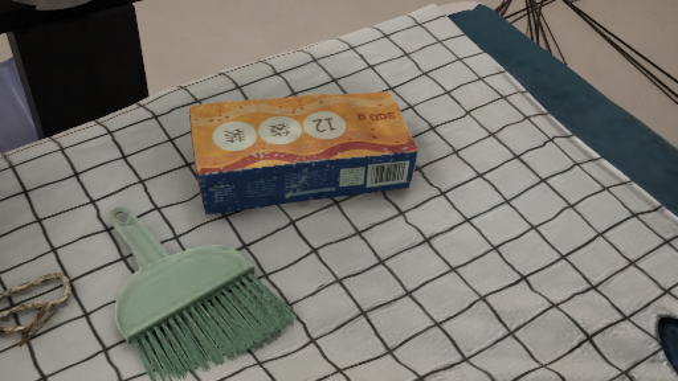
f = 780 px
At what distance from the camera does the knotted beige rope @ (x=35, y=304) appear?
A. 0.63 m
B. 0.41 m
A. 0.63 m
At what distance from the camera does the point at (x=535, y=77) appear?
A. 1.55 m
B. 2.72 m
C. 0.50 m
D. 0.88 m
D. 0.88 m
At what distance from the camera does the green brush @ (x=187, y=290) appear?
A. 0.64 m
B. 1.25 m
A. 0.64 m
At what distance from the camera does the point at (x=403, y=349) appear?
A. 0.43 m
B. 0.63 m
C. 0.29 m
B. 0.63 m
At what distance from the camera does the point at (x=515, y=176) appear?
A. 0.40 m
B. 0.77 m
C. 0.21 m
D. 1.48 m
B. 0.77 m
